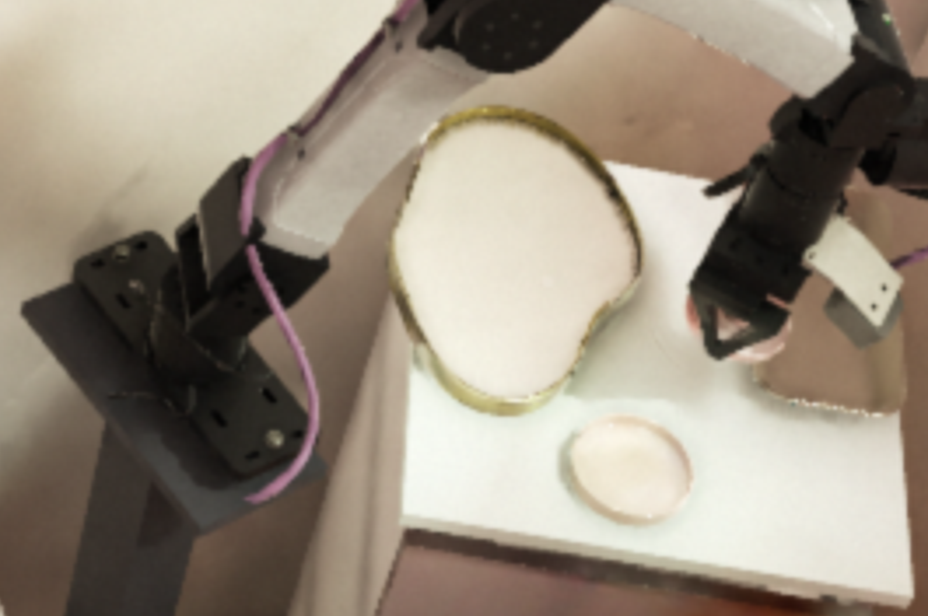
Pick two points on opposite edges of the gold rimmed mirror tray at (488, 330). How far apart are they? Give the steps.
True size ≈ 17.3 cm
Edge pixels: (406, 189), (597, 325)
Size in the image = sqrt((597 - 406)^2 + (325 - 189)^2) = 234 px
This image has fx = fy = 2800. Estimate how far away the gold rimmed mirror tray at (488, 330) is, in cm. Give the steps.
Depth = focal length * true size / size in the image = 2800 * 17.3 / 234 = 207.0 cm
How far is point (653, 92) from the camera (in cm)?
226.3
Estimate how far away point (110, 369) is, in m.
1.853
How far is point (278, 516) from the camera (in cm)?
256.8
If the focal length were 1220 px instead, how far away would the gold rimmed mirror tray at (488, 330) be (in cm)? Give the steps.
Depth = focal length * true size / size in the image = 1220 * 17.3 / 234 = 90.2 cm
